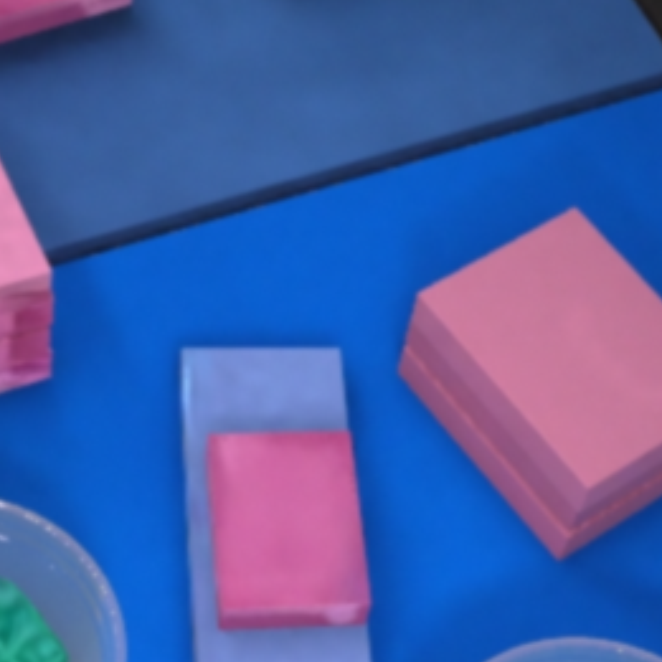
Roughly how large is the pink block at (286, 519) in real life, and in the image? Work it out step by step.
True size ≈ 8.4 cm
Edges: (279, 431), (295, 626)
Size in the image = √((295 - 279)² + (626 - 431)²) = 196 px
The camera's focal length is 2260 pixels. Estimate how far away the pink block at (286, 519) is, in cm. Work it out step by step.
Depth = focal length × true size / size in the image = 2260 × 8.4 / 196 = 96.9 cm
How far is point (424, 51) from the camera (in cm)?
112.7
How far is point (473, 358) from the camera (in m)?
0.949
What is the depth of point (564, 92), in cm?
112.4
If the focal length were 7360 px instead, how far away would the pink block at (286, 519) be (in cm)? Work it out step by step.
Depth = focal length × true size / size in the image = 7360 × 8.4 / 196 = 315.4 cm
